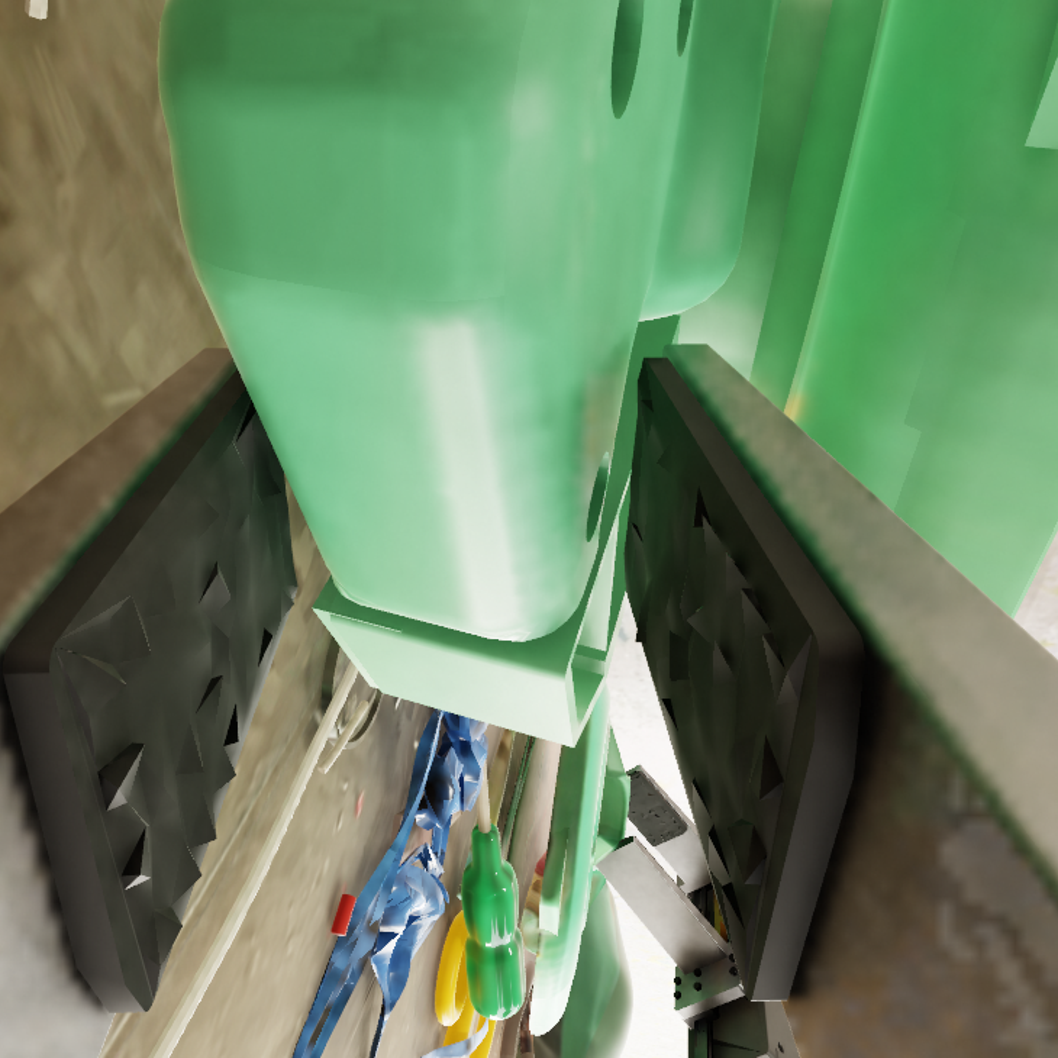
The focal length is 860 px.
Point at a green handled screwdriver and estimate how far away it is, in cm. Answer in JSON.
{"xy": [486, 870], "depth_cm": 30.7}
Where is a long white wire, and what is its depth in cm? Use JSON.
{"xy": [200, 977], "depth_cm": 13.3}
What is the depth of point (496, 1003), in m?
0.318
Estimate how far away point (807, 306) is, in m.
0.118
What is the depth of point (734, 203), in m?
0.090
